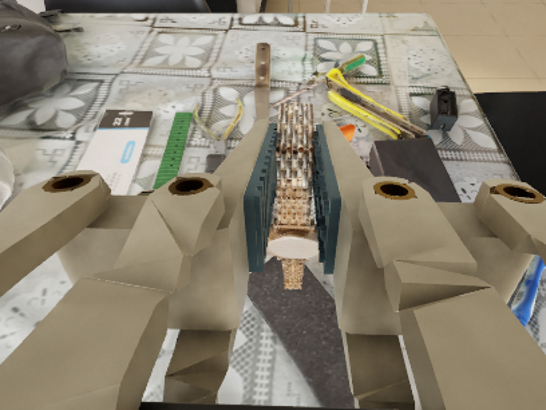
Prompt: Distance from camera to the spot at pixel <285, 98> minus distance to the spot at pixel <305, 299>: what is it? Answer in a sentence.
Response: The spot at pixel <285, 98> is 0.141 metres farther back.

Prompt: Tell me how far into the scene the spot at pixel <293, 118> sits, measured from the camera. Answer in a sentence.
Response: It's about 0.097 metres away.

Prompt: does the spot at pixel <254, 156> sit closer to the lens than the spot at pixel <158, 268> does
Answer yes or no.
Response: no

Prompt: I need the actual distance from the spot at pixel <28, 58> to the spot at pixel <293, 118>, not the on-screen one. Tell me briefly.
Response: About 0.461 metres, straight-line.

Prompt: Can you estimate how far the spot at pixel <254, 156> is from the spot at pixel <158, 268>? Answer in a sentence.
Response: It's about 0.044 metres.

